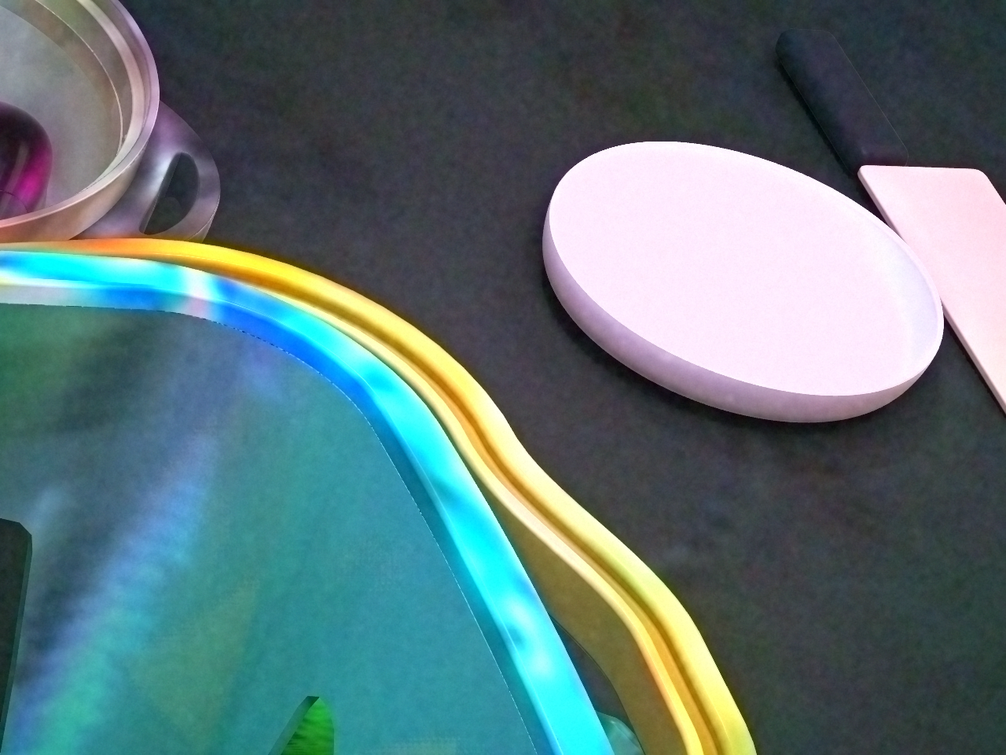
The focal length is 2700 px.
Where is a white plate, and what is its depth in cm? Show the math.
Position in the image: (633, 241)
Edge pixels: (548, 207), (931, 360)
Span in pixels = √((931 − 548)² + (360 − 207)²) = 412 px
True span ≈ 10.0 cm
Depth = focal length × true span ÷ span in pixels = 2700 × 10.0 ÷ 412 = 65.5 cm
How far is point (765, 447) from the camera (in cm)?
62.5
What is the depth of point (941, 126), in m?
0.76
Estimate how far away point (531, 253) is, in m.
0.66
